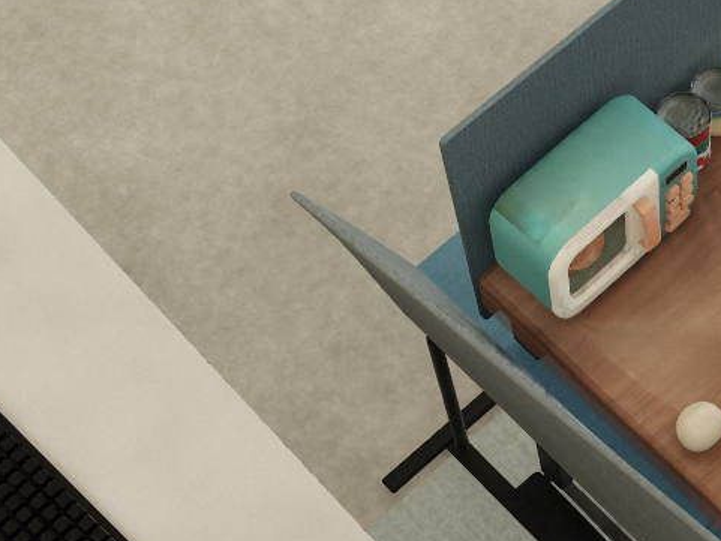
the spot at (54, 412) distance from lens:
1.95 meters
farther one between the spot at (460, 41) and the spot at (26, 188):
the spot at (460, 41)
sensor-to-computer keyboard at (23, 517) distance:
1.88 meters
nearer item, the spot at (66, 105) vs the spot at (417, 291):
the spot at (417, 291)
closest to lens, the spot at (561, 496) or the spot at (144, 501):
the spot at (144, 501)
